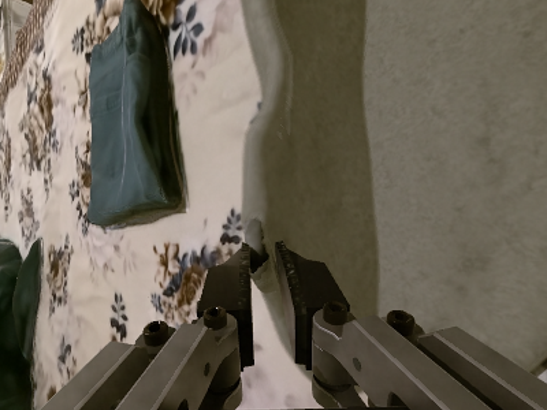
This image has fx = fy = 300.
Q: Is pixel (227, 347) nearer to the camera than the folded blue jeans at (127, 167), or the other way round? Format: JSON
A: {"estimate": "pixel (227, 347)"}
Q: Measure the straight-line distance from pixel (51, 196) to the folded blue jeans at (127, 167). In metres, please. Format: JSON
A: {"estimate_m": 0.585}
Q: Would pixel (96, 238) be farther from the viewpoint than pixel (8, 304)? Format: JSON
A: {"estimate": false}
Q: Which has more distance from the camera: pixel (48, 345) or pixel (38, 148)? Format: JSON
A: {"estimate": "pixel (38, 148)"}
